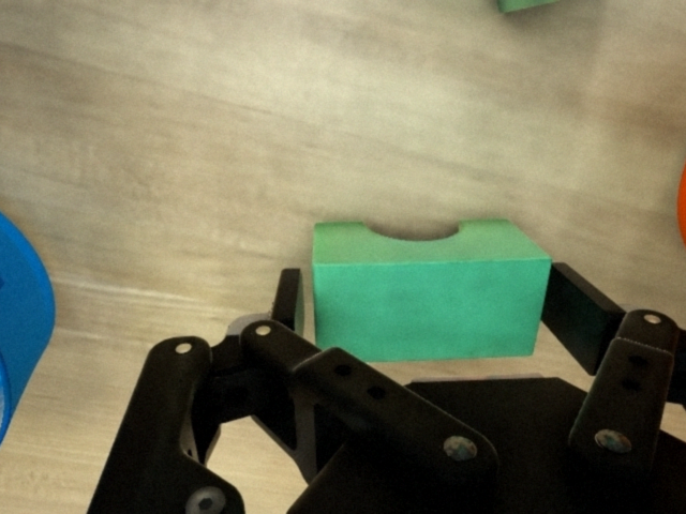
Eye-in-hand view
The camera sees the smaller green arch at pixel (494, 280) at a depth of 13.9cm.
The estimated distance from the smaller green arch at pixel (494, 280) to the spot at pixel (101, 292) is 15.0cm.
The distance between the lens and the spot at pixel (74, 75) is 14.6cm.
